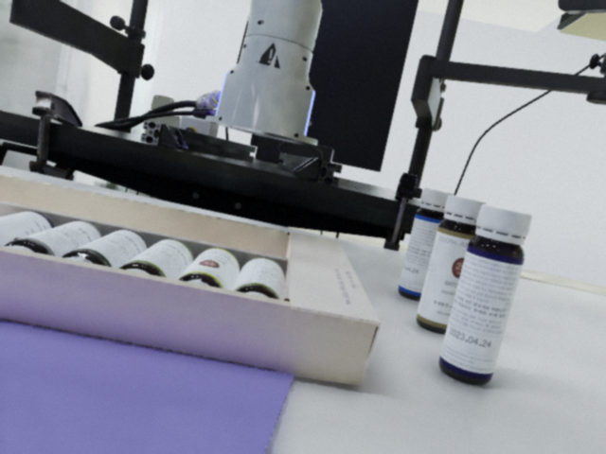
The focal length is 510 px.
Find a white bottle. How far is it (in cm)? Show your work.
Position in the image: (478, 302)
Edges: (462, 381), (499, 241)
Span in pixels = sqrt((499 - 462)^2 + (381 - 241)^2) = 145 px
Physical span ≈ 6.3 cm
Depth = focal length * physical span / span in pixels = 510 * 6.3 / 145 = 22.2 cm
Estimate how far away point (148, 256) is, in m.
0.218
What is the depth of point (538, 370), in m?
0.262
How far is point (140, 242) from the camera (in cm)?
25.6
